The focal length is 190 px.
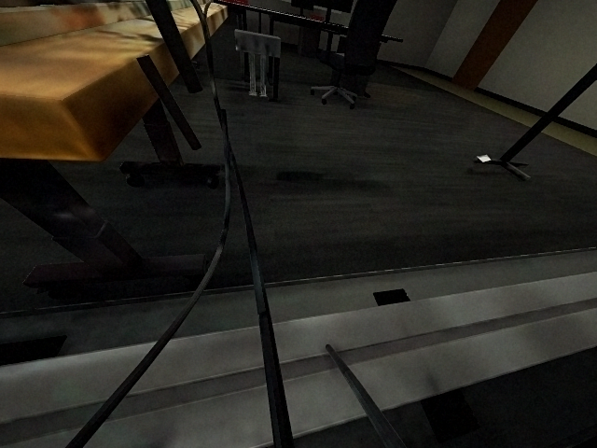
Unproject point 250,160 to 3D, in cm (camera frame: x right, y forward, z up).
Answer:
(-33.2, 129.6, 44.1)

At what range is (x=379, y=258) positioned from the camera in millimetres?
895

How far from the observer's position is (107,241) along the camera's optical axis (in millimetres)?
448

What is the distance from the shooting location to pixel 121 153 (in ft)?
3.74

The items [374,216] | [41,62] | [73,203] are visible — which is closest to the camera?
[41,62]

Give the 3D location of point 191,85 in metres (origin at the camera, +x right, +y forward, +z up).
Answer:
(-0.083, 0.145, 0.107)

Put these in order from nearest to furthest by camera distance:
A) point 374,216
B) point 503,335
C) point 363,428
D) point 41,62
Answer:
point 41,62 → point 503,335 → point 363,428 → point 374,216

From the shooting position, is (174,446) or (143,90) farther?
(143,90)

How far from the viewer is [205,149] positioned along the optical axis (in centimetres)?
130.0

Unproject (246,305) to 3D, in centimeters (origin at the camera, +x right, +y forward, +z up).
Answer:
(-8.1, 29.3, -12.8)

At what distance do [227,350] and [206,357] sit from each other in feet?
0.05

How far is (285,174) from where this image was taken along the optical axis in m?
1.25

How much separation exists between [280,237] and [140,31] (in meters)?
0.75

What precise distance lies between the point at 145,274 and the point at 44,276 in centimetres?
24.0

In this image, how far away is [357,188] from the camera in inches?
49.53

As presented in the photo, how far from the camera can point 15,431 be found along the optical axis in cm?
10.5

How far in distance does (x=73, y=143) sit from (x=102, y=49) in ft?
0.30

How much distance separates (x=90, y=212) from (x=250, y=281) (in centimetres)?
48.5

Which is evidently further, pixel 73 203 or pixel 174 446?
pixel 73 203

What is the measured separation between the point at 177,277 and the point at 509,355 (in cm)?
83.5

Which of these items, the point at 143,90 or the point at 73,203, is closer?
the point at 143,90

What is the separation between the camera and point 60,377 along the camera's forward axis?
0.389 ft

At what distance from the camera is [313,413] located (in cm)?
12.4
